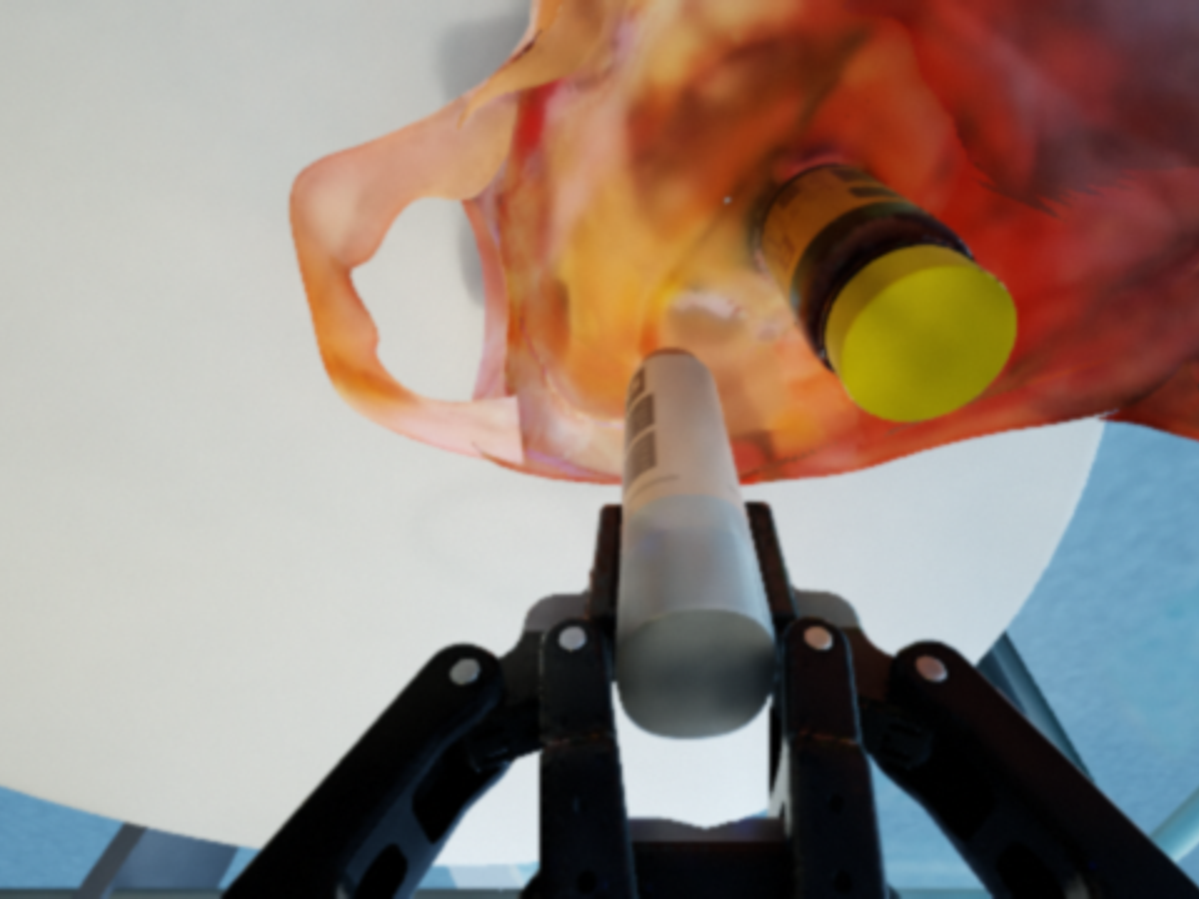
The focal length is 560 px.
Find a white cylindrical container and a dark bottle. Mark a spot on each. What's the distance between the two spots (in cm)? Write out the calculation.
White cylindrical container: at (668, 495), depth ≈ 12.3 cm
Dark bottle: at (833, 225), depth ≈ 15.2 cm
Gap across the image ≈ 8.4 cm
Depth gap = 15.2 - 12.3 = 2.9 cm
Distance = sqrt(gap across the image^2 + depth gap^2) = sqrt(8.4^2 + 2.9^2) = 8.9 cm
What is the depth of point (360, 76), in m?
0.191
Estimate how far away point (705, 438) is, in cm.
14.2
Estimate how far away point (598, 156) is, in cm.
20.3
